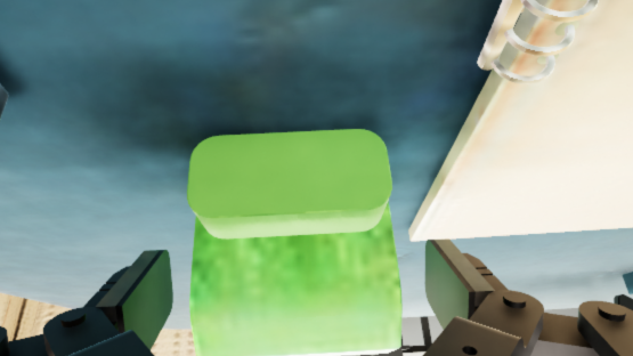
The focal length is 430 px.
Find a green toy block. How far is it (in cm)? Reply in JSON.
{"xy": [322, 284], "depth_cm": 12.7}
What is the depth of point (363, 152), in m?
0.126
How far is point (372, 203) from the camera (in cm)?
11.8
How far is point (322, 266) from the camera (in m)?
0.129
